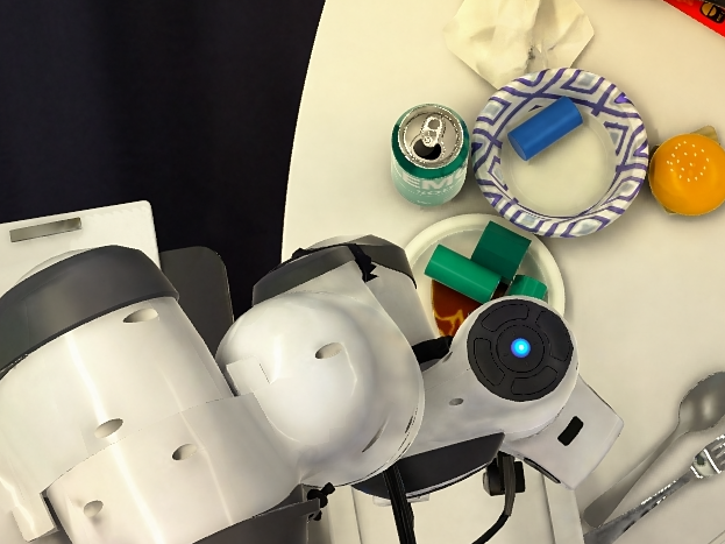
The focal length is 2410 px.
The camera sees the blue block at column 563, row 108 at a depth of 6.8 feet.
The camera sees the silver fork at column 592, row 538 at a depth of 6.7 feet.
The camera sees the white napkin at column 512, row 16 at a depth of 6.9 feet.
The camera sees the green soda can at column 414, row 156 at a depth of 6.5 feet.
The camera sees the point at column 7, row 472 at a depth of 4.1 feet.
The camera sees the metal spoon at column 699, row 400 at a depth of 6.8 feet.
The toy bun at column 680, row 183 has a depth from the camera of 6.8 feet.
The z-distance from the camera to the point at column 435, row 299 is 6.8 feet.
